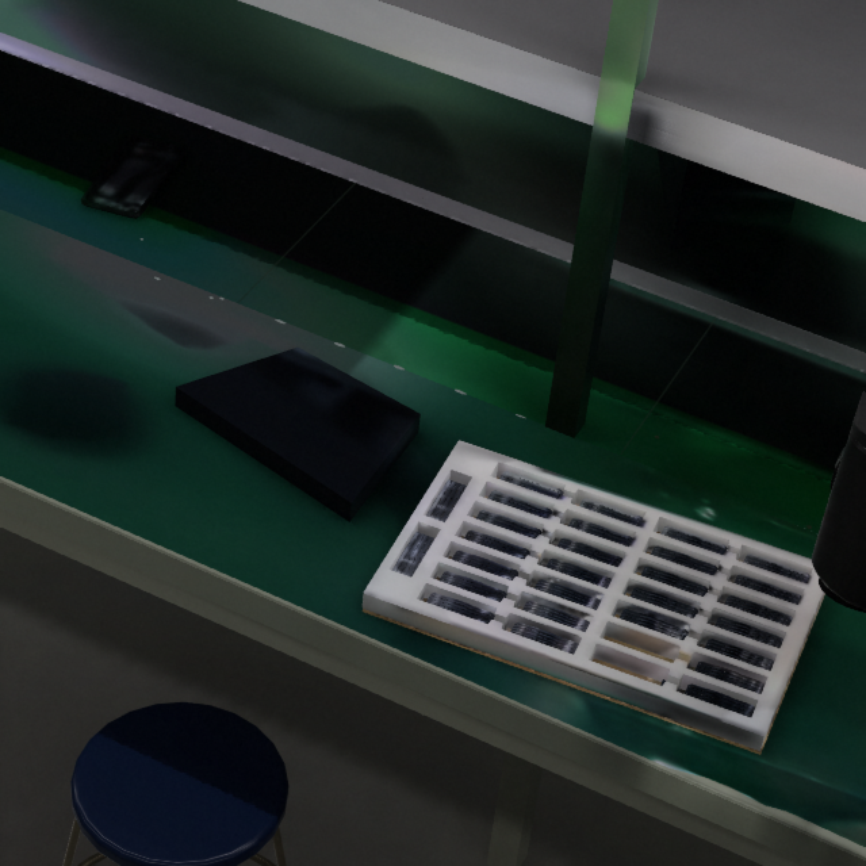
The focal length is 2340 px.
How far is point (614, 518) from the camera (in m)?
2.451
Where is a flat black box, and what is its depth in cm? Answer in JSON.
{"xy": [313, 414], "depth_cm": 252.7}
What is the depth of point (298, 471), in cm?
246.4
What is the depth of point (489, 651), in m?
2.317
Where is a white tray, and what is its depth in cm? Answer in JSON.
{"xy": [740, 605], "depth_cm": 238.2}
